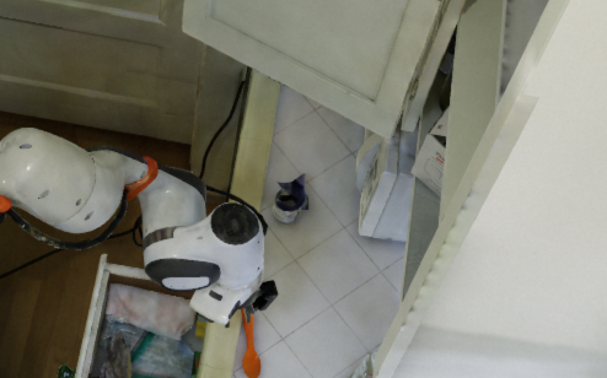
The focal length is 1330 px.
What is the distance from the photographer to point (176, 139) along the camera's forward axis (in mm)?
3480

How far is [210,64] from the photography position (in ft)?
9.433

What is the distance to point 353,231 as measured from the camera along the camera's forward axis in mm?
2433

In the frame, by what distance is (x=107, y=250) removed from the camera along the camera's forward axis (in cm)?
333.4

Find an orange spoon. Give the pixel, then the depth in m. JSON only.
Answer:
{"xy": [252, 365], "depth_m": 2.290}

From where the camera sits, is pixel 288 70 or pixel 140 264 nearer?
pixel 288 70

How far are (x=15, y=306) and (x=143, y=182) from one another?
1.436 metres

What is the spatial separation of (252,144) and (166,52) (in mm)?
727

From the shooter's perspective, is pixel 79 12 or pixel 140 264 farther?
pixel 140 264

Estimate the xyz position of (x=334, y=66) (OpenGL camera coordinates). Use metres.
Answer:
(0.049, 0.191, -2.069)

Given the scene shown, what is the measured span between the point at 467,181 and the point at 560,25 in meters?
0.328

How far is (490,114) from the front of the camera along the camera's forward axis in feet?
5.924

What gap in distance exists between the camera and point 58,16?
10.050ft

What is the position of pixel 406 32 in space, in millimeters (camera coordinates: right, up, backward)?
(147, 225, -1904)

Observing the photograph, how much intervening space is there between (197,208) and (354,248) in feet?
1.714

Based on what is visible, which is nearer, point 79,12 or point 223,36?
point 223,36

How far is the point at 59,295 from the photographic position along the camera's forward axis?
3.262m

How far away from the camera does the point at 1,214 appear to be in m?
1.675
